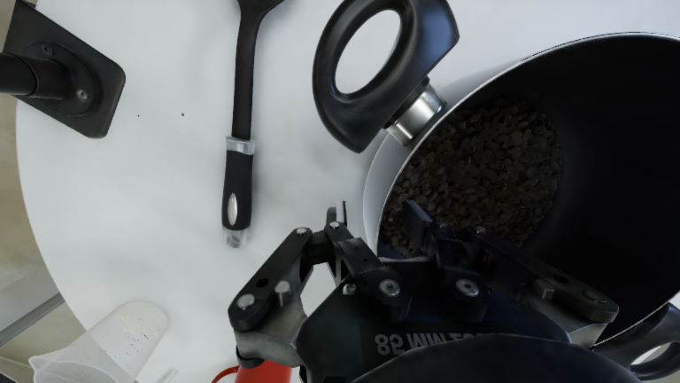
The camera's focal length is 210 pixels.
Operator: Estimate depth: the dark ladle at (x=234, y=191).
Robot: 20.5 centimetres
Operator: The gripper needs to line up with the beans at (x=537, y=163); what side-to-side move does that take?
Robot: 18.3 centimetres right
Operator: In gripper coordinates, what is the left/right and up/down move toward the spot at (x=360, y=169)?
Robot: 0.3 centimetres left / 1.5 centimetres up
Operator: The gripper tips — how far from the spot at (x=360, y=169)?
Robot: 7.0 centimetres
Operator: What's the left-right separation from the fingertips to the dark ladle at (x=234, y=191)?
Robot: 12.8 centimetres left
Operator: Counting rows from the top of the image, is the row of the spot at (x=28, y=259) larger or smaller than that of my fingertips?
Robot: larger
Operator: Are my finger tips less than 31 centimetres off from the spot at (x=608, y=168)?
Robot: yep
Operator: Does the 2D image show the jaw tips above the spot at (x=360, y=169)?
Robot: nope
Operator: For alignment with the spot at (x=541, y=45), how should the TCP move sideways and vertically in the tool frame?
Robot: 16.0 centimetres right / 13.0 centimetres up
